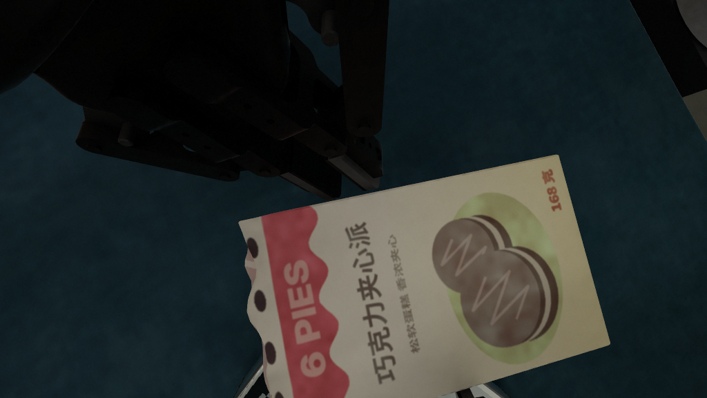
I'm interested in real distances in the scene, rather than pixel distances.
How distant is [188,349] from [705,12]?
0.553 metres

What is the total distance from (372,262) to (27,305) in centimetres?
30.9

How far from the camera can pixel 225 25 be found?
87 mm

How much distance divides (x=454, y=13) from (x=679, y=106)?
0.233 m

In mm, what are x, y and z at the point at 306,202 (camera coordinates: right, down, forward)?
(-41, 3, 316)

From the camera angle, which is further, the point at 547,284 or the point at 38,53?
the point at 547,284

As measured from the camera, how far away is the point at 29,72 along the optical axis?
0.228 ft

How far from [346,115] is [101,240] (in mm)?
285

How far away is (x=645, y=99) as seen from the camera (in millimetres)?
344

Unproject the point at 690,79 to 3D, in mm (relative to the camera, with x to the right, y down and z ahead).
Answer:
(346, -122, 371)

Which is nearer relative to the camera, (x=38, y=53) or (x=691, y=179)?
(x=38, y=53)

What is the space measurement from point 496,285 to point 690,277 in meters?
0.296

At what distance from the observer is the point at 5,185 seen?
30.0cm

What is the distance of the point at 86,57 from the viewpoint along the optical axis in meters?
0.097

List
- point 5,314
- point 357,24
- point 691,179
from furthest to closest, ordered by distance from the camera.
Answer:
point 691,179 > point 5,314 > point 357,24

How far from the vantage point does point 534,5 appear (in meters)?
0.342

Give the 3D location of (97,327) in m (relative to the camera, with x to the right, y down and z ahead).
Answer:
(-0.211, 0.106, 0.298)

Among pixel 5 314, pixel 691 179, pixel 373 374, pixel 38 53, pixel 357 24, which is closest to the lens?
pixel 38 53

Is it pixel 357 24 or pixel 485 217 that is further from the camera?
pixel 485 217

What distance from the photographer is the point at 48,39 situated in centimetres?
6.4

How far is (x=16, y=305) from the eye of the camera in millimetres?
295

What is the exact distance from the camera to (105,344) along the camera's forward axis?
0.977 feet

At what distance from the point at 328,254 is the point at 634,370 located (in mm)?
337
